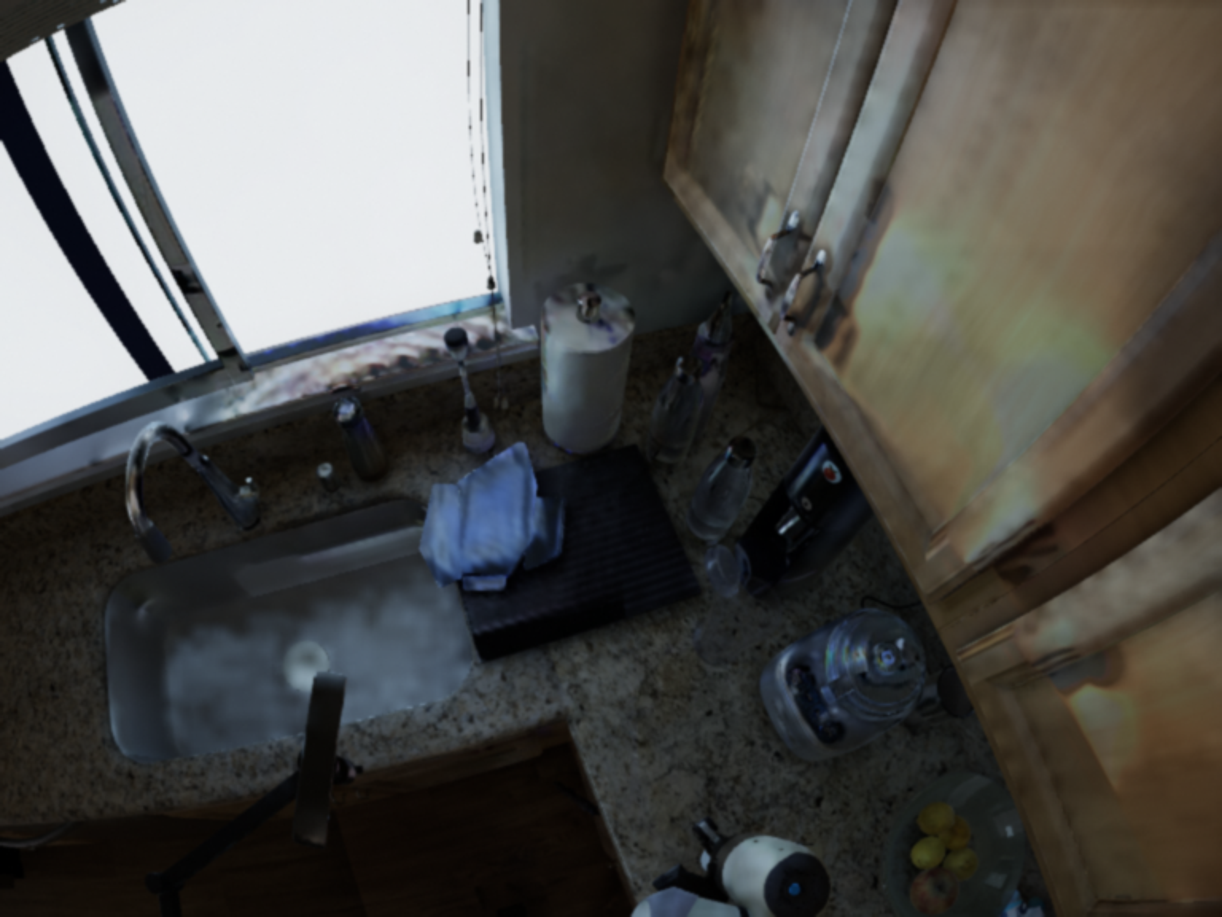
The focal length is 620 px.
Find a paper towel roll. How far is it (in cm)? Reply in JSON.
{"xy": [573, 317], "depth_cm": 96.9}
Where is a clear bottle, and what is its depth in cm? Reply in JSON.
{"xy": [731, 495], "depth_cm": 94.6}
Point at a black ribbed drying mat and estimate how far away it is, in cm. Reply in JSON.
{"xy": [603, 556], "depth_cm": 107.3}
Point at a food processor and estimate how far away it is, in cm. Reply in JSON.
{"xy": [847, 694], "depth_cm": 83.1}
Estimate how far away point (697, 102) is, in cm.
70.8
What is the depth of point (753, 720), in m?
0.954
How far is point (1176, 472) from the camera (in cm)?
28.1
